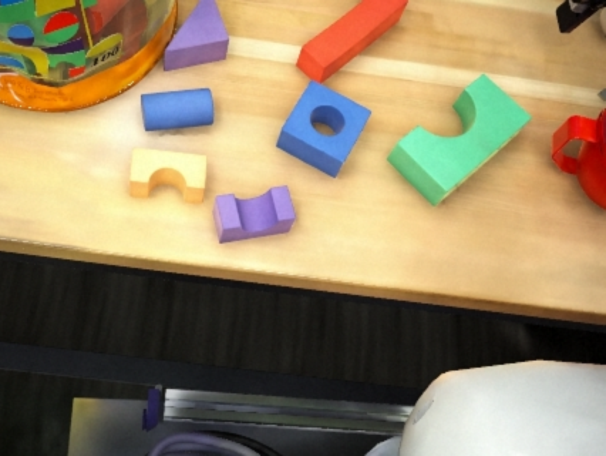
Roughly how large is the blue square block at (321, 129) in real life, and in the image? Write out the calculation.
True span ≈ 8.5 cm
Endpoints: (304, 162), (341, 94)
Span in pixels = √((341 - 304)² + (162 - 94)²) = 77 px
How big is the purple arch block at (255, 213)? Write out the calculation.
True span ≈ 8.2 cm
Endpoints: (213, 220), (292, 207)
Span in pixels = √((292 - 213)² + (220 - 207)²) = 80 px
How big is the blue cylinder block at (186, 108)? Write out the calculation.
True span ≈ 7.5 cm
Endpoints: (142, 112), (213, 106)
Span in pixels = √((213 - 142)² + (112 - 106)²) = 71 px
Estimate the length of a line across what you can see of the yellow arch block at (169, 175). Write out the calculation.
True span ≈ 7.6 cm
Endpoints: (130, 172), (205, 179)
Span in pixels = √((205 - 130)² + (179 - 172)²) = 75 px
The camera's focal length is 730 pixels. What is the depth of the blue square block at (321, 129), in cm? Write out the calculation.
Depth = focal length · true span / span in pixels = 730 · 8.5 / 77 = 80.6 cm
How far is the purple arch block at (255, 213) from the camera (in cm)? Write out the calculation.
Depth = focal length · true span / span in pixels = 730 · 8.2 / 80 = 74.8 cm
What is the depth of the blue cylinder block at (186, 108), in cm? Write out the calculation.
Depth = focal length · true span / span in pixels = 730 · 7.5 / 71 = 77.1 cm
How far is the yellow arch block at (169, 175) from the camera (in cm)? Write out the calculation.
Depth = focal length · true span / span in pixels = 730 · 7.6 / 75 = 74.0 cm
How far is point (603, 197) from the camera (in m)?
0.798
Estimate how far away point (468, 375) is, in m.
0.340
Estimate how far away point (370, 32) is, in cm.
83.7
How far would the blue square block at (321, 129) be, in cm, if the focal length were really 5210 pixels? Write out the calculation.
Depth = focal length · true span / span in pixels = 5210 · 8.5 / 77 = 575.1 cm
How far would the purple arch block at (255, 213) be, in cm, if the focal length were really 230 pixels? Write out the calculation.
Depth = focal length · true span / span in pixels = 230 · 8.2 / 80 = 23.6 cm
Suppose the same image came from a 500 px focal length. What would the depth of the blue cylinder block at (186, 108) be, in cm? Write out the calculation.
Depth = focal length · true span / span in pixels = 500 · 7.5 / 71 = 52.8 cm
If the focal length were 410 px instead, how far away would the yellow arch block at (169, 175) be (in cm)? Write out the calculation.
Depth = focal length · true span / span in pixels = 410 · 7.6 / 75 = 41.5 cm
